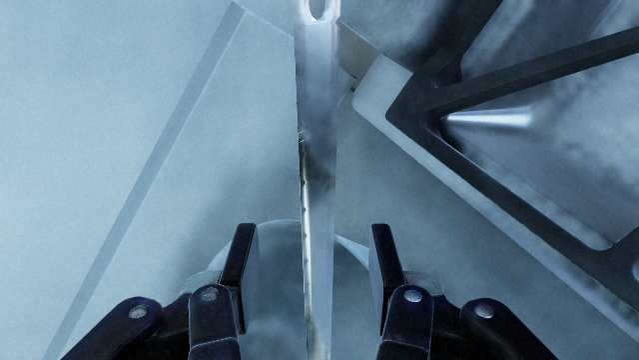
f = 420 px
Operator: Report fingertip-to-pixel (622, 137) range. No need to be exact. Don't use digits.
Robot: Seventeen centimetres
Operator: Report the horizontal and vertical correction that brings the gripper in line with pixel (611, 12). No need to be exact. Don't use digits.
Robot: Right by sixteen centimetres, up by eight centimetres
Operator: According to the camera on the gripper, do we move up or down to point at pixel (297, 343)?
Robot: Down
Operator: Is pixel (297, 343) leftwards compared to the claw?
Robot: Yes
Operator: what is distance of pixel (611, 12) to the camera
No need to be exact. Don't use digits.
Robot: Twenty-two centimetres
